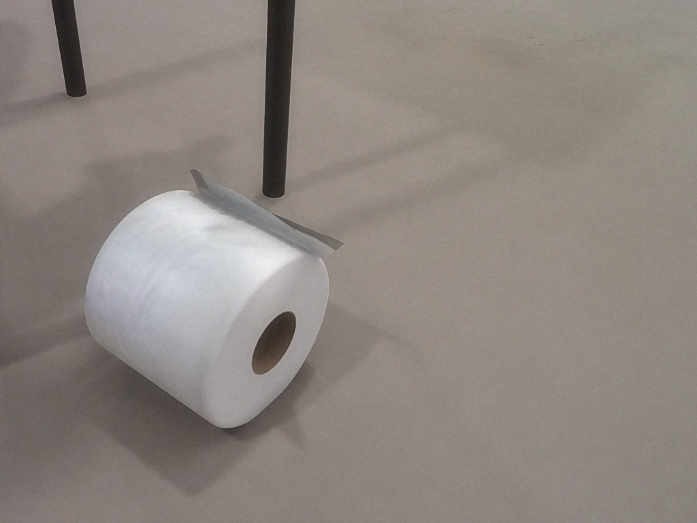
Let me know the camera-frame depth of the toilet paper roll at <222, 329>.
0.344 m
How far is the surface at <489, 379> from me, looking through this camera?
0.466 m
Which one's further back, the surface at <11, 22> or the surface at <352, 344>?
the surface at <11, 22>
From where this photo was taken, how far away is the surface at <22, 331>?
0.454 m
